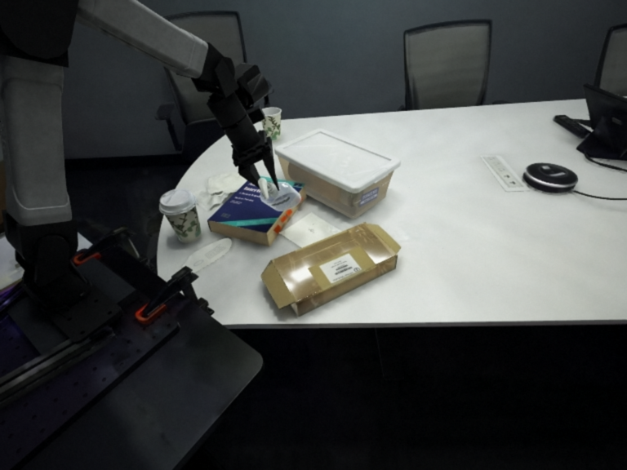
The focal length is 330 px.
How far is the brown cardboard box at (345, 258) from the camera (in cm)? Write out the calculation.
Physical size ≈ 30.9 cm
Opposite edges: (271, 295), (391, 237)
Apparent size = √((391 − 271)² + (295 − 237)²) = 133 px
Distance from the camera = focal length × physical size / apparent size = 330 × 30.9 / 133 = 76.7 cm
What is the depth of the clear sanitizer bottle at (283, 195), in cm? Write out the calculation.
Physical size ≈ 6.9 cm
Opposite edges: (268, 205), (294, 189)
Apparent size = √((294 − 268)² + (205 − 189)²) = 31 px
Distance from the camera = focal length × physical size / apparent size = 330 × 6.9 / 31 = 73.5 cm
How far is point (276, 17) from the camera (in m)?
2.08
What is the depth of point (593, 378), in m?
1.25
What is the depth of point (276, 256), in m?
0.81
